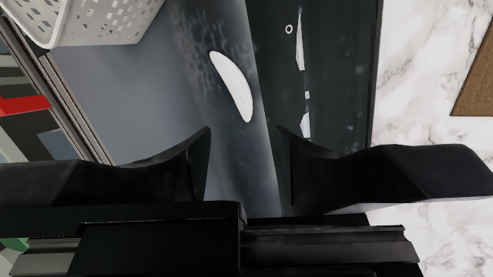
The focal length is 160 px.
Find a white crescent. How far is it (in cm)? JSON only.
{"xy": [223, 67], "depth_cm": 22.4}
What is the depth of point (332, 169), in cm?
6.1
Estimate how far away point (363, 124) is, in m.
0.217
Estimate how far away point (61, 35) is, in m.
0.166
